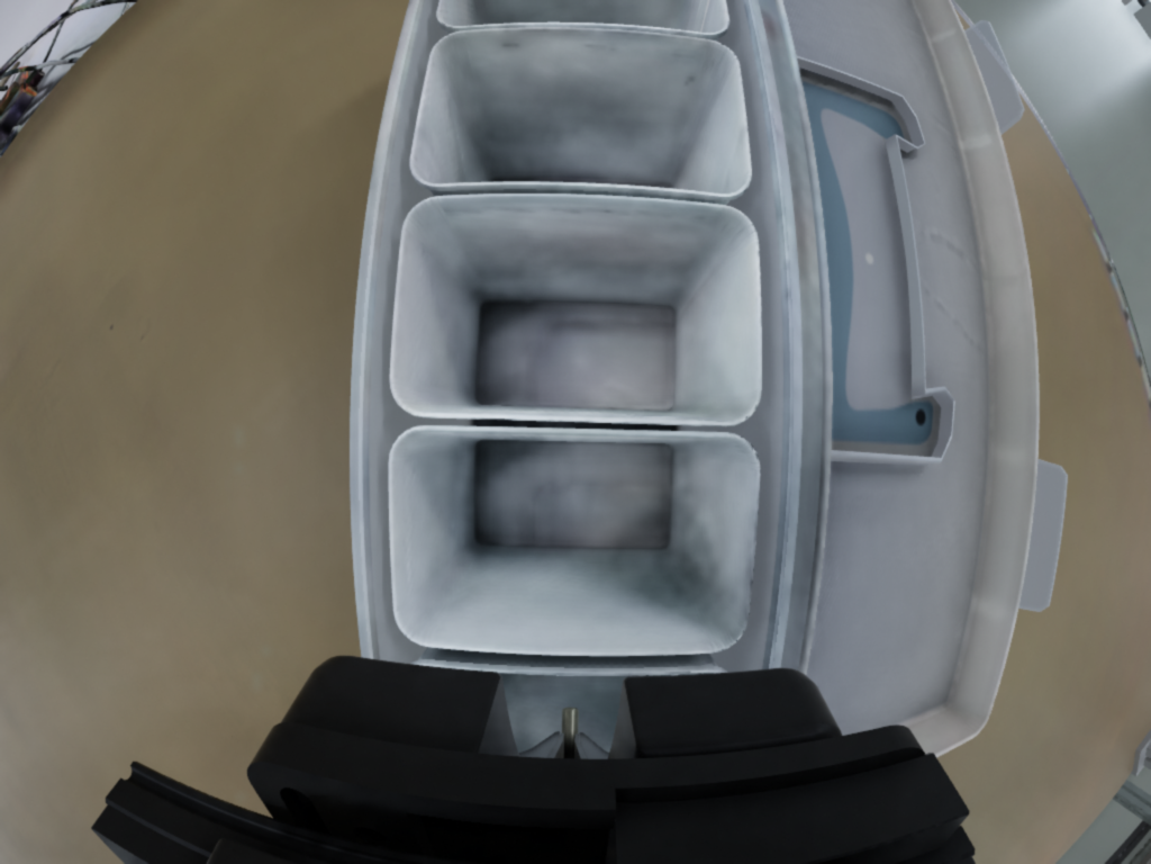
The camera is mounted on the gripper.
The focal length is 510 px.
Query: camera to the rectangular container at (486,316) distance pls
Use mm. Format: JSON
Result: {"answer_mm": 208}
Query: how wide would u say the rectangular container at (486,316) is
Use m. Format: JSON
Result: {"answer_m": 0.057}
